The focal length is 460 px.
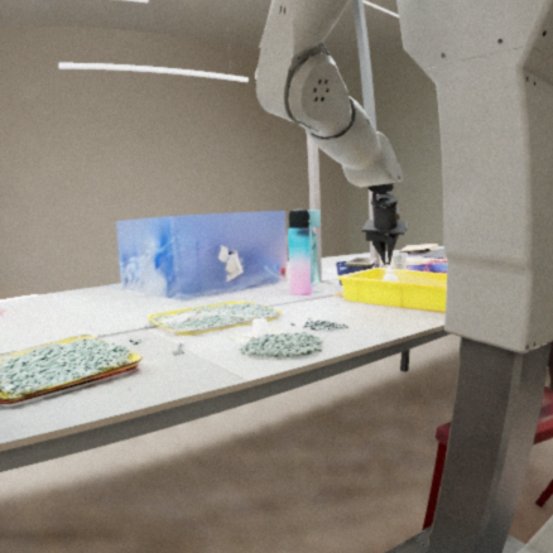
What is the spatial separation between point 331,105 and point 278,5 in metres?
0.172

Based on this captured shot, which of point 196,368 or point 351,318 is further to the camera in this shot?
point 351,318

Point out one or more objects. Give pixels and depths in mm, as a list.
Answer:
- blue box (237, 246): 1426 mm
- yellow plastic bin (418, 294): 1077 mm
- red stool (549, 426): 1021 mm

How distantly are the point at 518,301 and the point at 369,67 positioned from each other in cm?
129.1

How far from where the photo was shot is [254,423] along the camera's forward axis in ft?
6.989

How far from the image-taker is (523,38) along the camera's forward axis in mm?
508

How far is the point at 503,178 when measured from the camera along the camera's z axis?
580 millimetres

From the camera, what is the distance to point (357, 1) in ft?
5.080

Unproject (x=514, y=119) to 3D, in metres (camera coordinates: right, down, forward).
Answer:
(0.324, -0.216, 0.549)

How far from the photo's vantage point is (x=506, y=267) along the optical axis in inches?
23.55

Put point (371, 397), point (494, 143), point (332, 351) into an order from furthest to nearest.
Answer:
point (371, 397), point (332, 351), point (494, 143)

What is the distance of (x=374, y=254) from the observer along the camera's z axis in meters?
1.688

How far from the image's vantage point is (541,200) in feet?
1.858

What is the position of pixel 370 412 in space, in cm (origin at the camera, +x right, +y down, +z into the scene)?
(48.6, 67.1, 222.9)

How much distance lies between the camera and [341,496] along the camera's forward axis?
1513 millimetres

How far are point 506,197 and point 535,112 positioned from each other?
0.130 metres

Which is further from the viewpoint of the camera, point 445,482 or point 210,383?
point 445,482

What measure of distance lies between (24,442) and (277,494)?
1273mm
